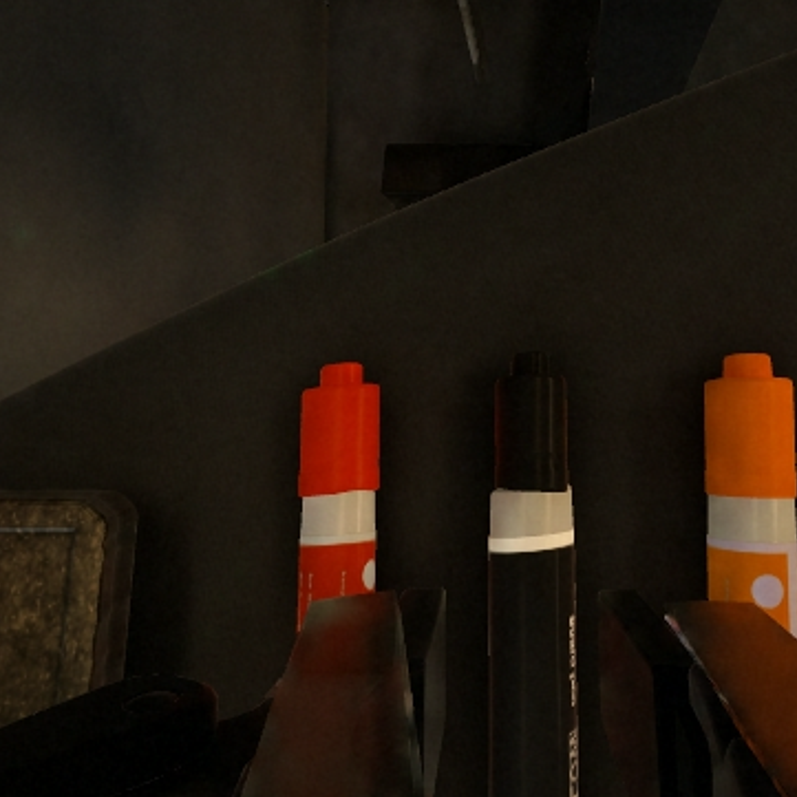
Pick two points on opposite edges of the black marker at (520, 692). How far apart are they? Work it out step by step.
Physical span ≈ 1.8 cm
Edges: (490, 692), (576, 692)
Apparent span = 576 - 490 = 86 px
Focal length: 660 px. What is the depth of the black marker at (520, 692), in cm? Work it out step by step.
Depth = focal length · physical span / apparent span = 660 · 1.8 / 86 = 13.8 cm
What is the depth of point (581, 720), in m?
0.15
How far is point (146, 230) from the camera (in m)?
0.53
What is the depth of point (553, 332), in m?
0.16
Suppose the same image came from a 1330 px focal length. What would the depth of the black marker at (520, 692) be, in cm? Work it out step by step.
Depth = focal length · physical span / apparent span = 1330 · 1.8 / 86 = 27.8 cm
